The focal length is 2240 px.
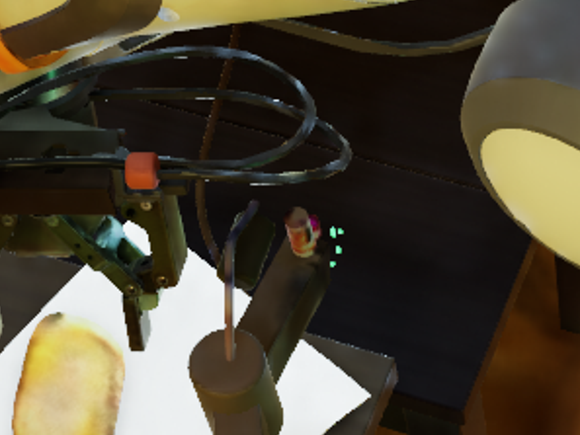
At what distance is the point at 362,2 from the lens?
78.5 cm

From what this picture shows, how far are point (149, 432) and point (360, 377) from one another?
12.3cm

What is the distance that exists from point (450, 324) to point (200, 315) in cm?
34.6

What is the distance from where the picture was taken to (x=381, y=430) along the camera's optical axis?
205.9 cm

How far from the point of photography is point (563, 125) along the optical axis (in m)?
0.64

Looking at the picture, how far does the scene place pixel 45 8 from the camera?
83.5 centimetres

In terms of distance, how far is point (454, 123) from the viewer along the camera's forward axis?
1680 mm

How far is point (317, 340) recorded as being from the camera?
1274 millimetres

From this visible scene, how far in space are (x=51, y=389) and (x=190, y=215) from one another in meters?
0.42

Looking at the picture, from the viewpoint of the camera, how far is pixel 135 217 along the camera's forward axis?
1.15 meters

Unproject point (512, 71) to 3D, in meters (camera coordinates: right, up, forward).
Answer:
(0.064, 0.042, 0.649)

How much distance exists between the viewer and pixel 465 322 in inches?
62.70

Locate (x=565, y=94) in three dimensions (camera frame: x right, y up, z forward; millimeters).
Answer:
(78, 35, 636)

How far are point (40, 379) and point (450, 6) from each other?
0.59 meters

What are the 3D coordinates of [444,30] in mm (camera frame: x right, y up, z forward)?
(118, 144, 1725)

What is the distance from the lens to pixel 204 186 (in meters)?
1.68
